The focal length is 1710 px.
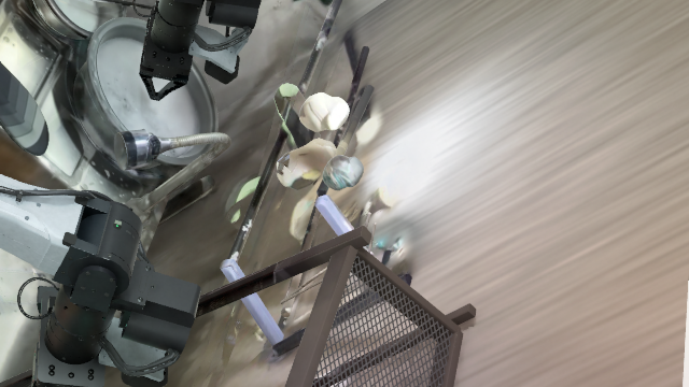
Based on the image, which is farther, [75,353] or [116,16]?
[116,16]

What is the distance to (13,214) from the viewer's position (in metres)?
1.499

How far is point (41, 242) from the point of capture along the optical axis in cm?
150.8

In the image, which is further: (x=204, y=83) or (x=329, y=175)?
(x=204, y=83)

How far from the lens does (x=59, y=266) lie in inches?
59.99

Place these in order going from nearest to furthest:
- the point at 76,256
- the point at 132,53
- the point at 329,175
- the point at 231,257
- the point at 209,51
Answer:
the point at 76,256 → the point at 329,175 → the point at 231,257 → the point at 209,51 → the point at 132,53

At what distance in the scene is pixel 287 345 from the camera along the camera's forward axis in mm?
1991

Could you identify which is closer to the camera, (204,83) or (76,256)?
(76,256)

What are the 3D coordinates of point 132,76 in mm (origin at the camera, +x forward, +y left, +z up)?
(2430, 301, 166)

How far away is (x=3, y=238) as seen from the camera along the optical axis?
151.6cm

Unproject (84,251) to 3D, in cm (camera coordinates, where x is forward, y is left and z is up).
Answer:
(150.6, 23.0, -5.1)

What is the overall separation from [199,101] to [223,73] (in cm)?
18.7

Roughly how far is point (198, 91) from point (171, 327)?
0.959 meters

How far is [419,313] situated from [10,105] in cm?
82.4

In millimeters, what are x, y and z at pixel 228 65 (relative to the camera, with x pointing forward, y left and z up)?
(2323, 158, 175)

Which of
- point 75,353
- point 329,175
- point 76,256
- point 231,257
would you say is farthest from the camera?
point 231,257

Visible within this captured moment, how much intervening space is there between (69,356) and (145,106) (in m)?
0.830

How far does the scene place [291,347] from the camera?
1.992 m

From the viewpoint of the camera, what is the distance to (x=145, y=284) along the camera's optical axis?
1.582 meters

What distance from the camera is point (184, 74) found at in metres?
2.303

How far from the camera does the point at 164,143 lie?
2.098 m

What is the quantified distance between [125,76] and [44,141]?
0.170 m

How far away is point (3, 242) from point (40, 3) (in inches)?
36.88
